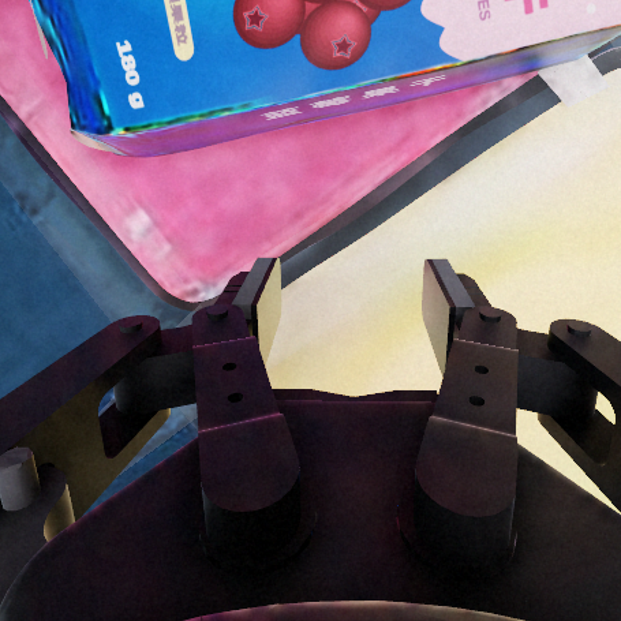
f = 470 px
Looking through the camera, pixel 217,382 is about 9 cm away.
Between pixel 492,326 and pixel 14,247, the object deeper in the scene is pixel 14,247.
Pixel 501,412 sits 8 cm from the camera.
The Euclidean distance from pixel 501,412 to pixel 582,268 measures 20 cm.
